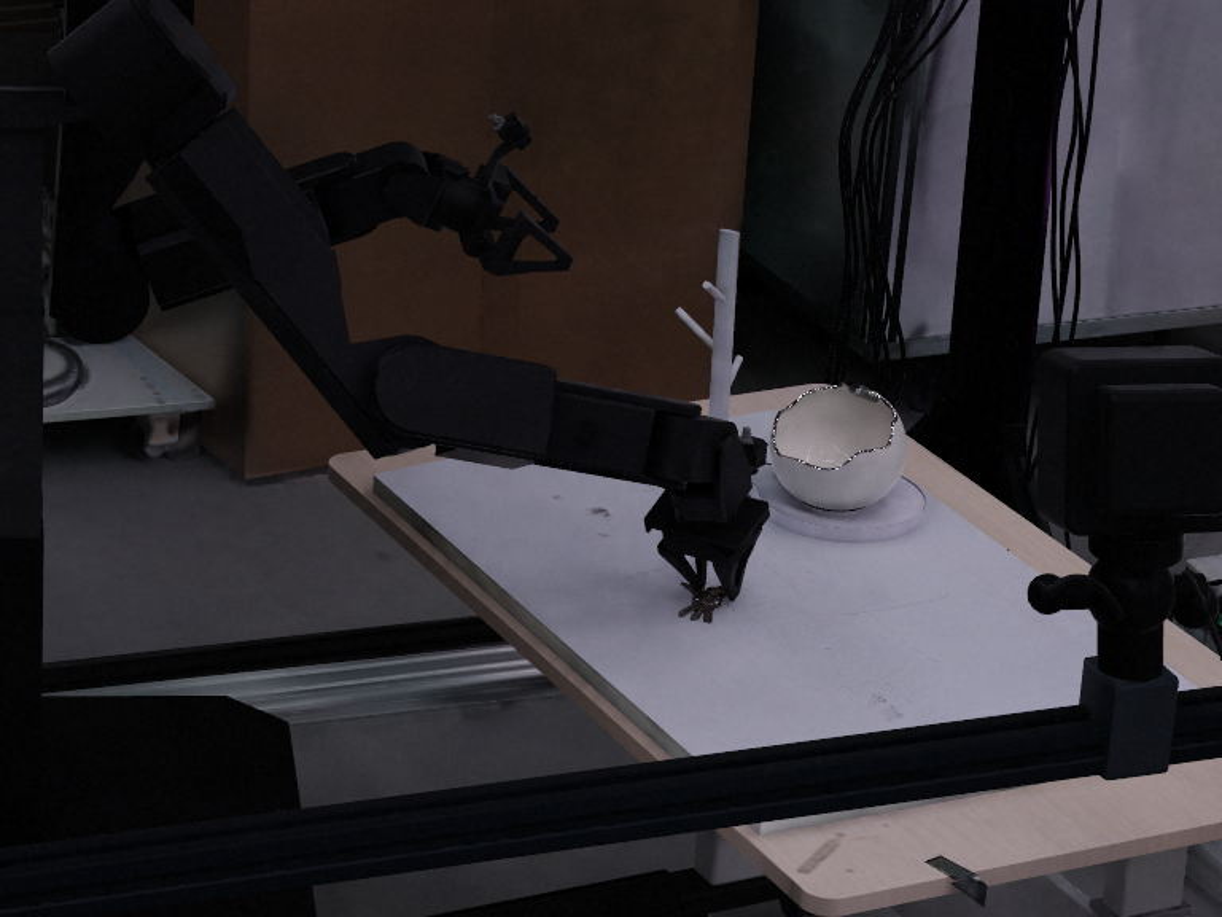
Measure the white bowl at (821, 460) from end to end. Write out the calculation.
Physical size ~ 13.3 cm
Opposite edges: (778, 478), (900, 417)
Size in the image = sqrt((900 - 778)**2 + (478 - 417)**2) = 136 px
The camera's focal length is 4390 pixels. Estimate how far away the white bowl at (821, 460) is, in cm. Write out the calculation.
Depth = focal length * physical size / size in the image = 4390 * 13.3 / 136 = 429.3 cm
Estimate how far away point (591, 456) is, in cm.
390.9
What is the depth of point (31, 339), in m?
4.051
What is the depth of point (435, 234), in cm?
574.7
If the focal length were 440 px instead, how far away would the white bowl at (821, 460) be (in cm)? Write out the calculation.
Depth = focal length * physical size / size in the image = 440 * 13.3 / 136 = 43.0 cm
